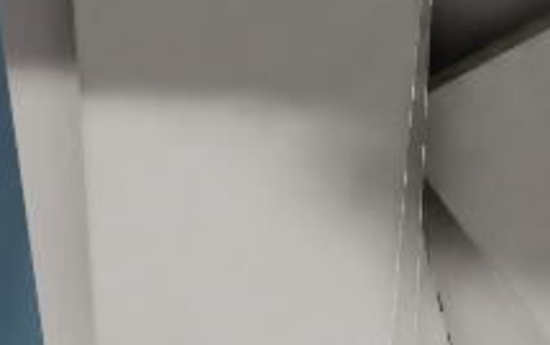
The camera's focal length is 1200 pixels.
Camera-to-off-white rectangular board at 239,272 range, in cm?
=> 14.0
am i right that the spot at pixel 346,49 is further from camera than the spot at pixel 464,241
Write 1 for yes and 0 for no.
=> 0
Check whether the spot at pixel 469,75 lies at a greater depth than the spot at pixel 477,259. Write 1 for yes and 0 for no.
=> 0
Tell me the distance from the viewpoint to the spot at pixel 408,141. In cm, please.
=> 12.7
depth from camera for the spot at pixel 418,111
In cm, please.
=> 12.8
